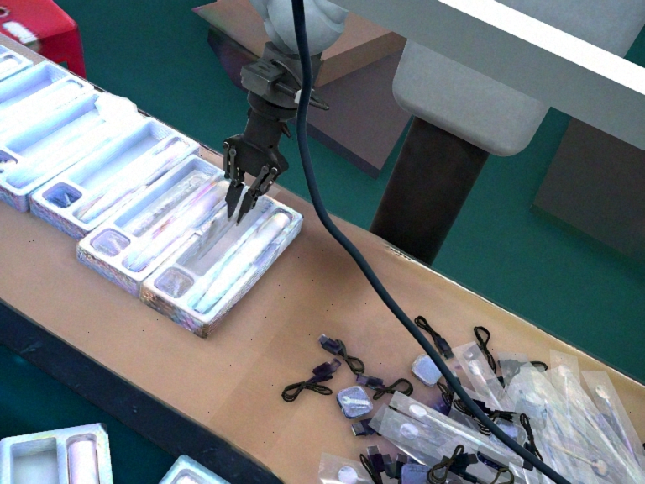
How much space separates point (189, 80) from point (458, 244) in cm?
123.4

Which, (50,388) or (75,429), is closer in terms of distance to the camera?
(75,429)

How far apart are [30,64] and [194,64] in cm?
163.0

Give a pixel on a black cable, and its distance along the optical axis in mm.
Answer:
(303, 54), 411 mm

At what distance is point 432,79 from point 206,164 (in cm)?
38.1

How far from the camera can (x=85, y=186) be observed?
3.256 feet

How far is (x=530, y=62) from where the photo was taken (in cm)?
32.3

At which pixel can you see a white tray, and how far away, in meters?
(215, 192), 1.006 meters

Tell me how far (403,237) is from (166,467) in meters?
0.536

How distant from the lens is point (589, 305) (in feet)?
7.341

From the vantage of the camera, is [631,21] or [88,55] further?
[88,55]

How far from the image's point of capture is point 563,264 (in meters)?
2.356

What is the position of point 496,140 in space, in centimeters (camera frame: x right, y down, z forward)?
(23.8, -13.8, 89.8)

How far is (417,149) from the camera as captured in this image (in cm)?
99.2

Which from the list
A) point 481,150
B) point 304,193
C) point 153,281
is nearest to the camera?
point 153,281

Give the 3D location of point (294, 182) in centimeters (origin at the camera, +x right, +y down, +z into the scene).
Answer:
(-9.9, -20.9, 232.5)

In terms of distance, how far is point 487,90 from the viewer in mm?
863

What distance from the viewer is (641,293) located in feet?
7.687

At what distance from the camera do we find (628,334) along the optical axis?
7.170 ft
